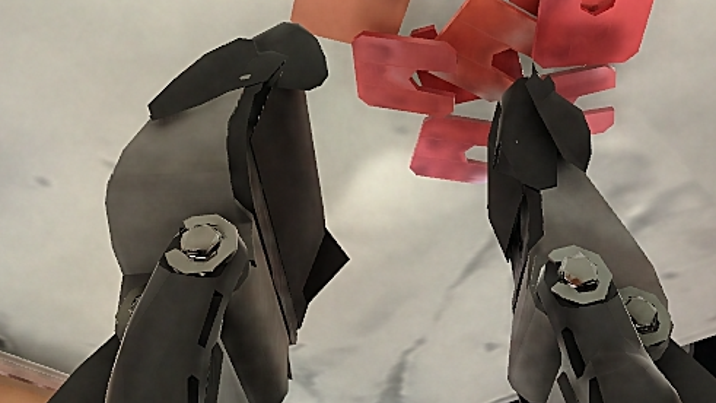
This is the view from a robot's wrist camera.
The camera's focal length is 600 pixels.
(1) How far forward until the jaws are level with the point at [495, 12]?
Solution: 0.9cm.
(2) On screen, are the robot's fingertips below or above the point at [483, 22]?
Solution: Below.
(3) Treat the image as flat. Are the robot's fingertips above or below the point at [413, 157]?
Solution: Above.
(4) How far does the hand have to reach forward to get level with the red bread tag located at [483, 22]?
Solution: 0.9cm.
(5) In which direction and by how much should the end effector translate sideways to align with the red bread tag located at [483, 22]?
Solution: Right 1.5cm.
